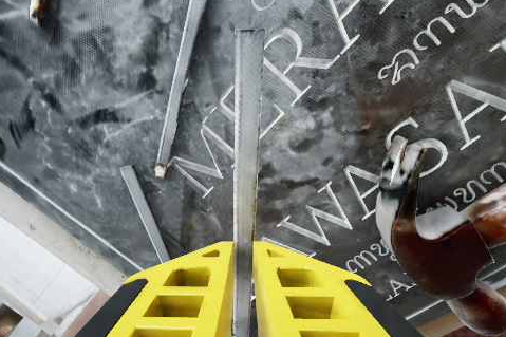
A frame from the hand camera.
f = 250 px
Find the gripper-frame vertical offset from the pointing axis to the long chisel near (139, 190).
You'd move 0.016 metres down.
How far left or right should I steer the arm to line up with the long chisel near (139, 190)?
Just about 0.067 metres to the left.
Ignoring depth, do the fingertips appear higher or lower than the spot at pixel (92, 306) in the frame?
The fingertips are higher in the frame.
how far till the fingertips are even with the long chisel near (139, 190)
Around 0.070 metres forward.
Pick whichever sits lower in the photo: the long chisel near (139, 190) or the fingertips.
The fingertips are lower in the photo.
